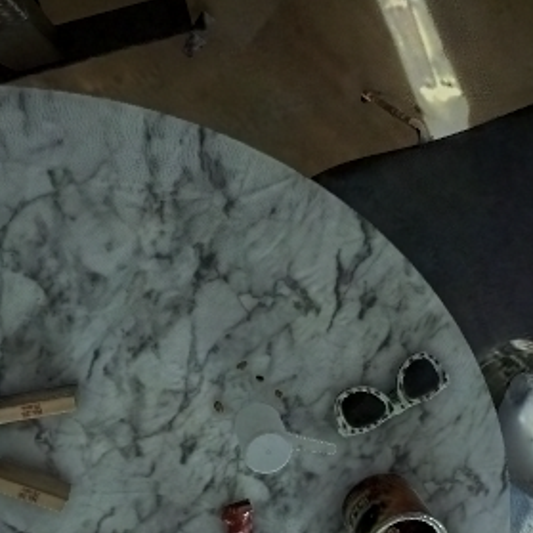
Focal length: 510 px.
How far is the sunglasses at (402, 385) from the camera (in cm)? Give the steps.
Actual size ≈ 11.6 cm
Opposite edges: (336, 421), (441, 366)
Apparent size = √((441 − 336)² + (421 − 366)²) = 119 px
Distance = focal length × actual size / apparent size = 510 × 11.6 / 119 = 49.7 cm
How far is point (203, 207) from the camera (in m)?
0.441
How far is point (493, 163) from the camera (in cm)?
72.4
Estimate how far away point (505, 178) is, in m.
0.726
